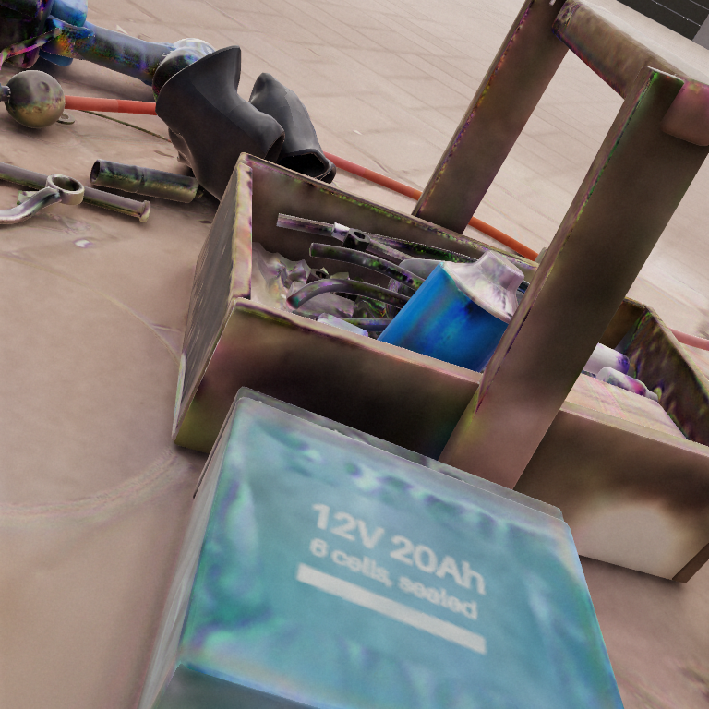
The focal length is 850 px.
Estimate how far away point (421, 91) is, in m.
1.482
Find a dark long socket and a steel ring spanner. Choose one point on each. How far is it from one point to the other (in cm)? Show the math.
Dark long socket: at (146, 176), depth ≈ 68.2 cm
Steel ring spanner: at (63, 197), depth ≈ 59.7 cm
Difference in the image plane ≈ 5.0 cm
Depth difference = 68.2 - 59.7 = 8.5 cm
Distance = √(difference in the image plane² + depth difference²) = √(5.0² + 8.5²) = 9.9 cm
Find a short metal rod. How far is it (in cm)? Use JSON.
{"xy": [138, 212], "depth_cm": 65.1}
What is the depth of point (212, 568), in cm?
30.8
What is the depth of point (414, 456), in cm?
42.8
